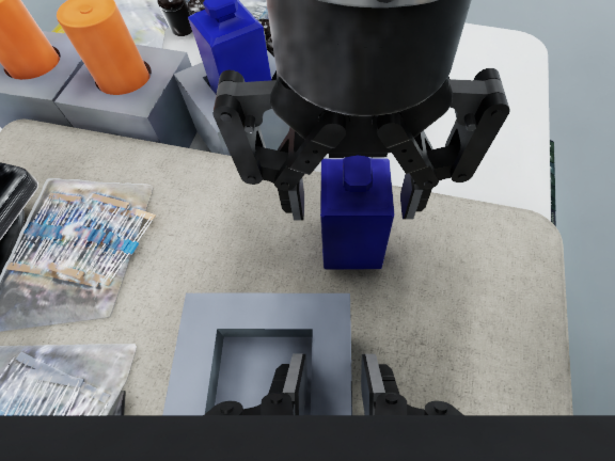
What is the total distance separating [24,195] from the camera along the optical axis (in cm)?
31.1

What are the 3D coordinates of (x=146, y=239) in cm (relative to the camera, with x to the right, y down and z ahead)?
(-12.6, 0.7, 33.6)

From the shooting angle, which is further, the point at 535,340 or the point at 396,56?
the point at 535,340

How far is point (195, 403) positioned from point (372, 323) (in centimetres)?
13.5

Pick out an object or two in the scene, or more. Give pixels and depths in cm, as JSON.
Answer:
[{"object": "orange cylinder", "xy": [25, 52], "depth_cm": 38.1}, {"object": "blue rectangular block", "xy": [347, 229], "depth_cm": 26.0}]

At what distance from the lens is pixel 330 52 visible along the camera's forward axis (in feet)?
0.45

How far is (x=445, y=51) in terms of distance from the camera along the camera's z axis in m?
0.14

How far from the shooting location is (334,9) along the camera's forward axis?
0.402ft

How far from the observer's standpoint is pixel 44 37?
1.294 feet

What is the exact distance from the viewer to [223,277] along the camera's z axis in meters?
0.32

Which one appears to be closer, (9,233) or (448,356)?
(448,356)

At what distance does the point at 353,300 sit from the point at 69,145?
11.50 inches

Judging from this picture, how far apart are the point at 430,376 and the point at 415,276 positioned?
0.234 ft

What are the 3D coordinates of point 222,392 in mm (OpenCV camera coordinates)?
(-43, 83, 216)

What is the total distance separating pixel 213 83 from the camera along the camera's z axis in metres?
0.38

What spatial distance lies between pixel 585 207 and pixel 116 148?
4.201 feet

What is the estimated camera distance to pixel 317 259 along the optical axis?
0.32 metres

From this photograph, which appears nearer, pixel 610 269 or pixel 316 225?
pixel 316 225
